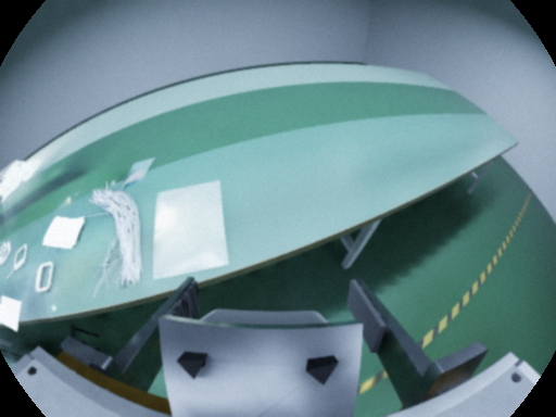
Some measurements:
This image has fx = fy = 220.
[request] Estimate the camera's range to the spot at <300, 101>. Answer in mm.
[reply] 860 mm
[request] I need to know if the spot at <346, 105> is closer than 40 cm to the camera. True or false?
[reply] False
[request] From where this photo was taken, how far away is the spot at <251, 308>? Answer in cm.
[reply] 106.1 cm
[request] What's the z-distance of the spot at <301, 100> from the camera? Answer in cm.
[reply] 86.8 cm
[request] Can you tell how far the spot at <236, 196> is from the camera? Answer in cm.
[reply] 51.5 cm
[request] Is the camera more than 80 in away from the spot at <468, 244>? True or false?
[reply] False
